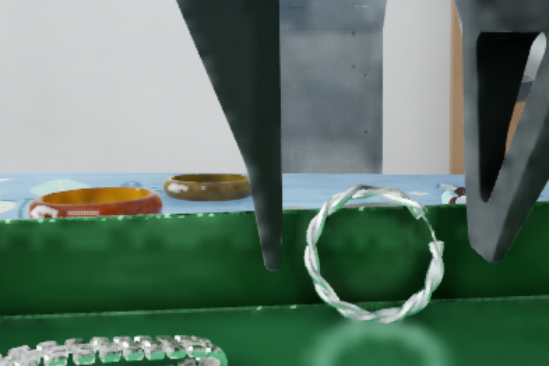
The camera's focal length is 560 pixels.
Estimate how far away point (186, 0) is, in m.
0.105
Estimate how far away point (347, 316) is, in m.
0.168
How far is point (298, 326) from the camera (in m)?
0.166
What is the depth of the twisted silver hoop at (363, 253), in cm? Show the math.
True span ≈ 4.1 cm
Endpoints: (304, 253), (442, 253)
Apparent span = 442 - 304 = 138 px
Depth = focal length · true span / apparent span = 560 · 4.1 / 138 = 16.6 cm
